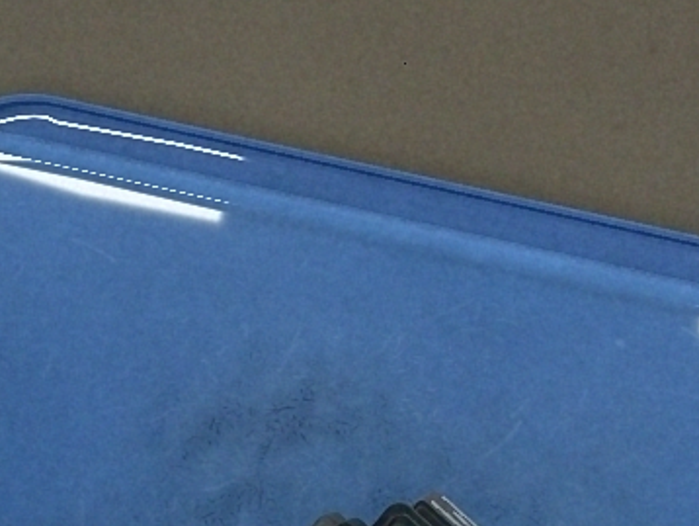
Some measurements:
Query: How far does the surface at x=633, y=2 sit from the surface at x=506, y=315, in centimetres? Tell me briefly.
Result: Going straight from the surface at x=506, y=315 to the surface at x=633, y=2 covers 13.1 centimetres.
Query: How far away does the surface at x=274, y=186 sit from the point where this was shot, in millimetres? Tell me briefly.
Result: Looking through the camera, the surface at x=274, y=186 is about 284 millimetres away.
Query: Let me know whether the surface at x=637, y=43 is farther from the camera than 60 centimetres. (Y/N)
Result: N
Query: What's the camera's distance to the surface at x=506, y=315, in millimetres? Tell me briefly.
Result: The surface at x=506, y=315 sits 236 millimetres from the camera.
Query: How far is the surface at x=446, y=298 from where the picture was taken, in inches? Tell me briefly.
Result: The surface at x=446, y=298 appears at a camera distance of 9.4 inches.
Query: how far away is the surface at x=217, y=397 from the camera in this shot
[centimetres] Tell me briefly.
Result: From where the picture was taken, the surface at x=217, y=397 is about 23.9 centimetres away.
